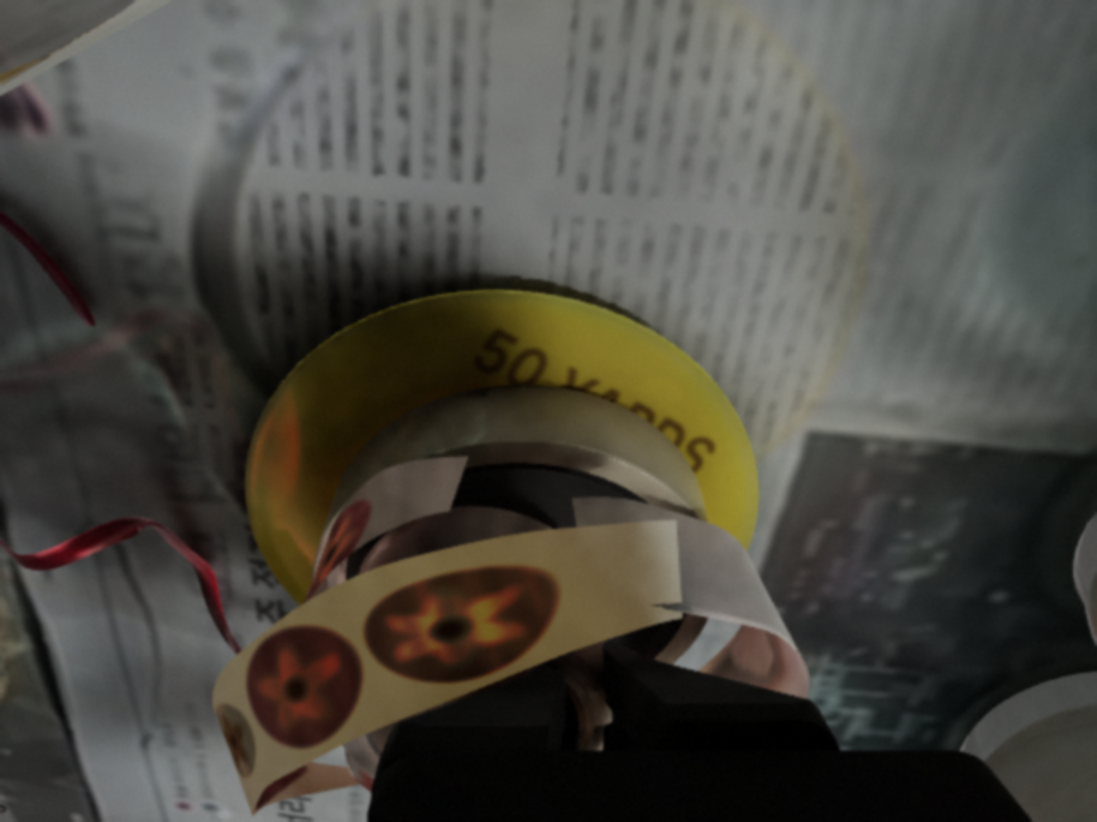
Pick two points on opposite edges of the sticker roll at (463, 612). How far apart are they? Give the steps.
Physical size ≈ 9.3 cm
Endpoints: (234, 656), (750, 559)
Size in the image = √((750 − 234)² + (656 − 559)²) = 525 px
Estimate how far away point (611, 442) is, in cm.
17.4
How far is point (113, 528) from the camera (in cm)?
19.7
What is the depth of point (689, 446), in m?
0.196
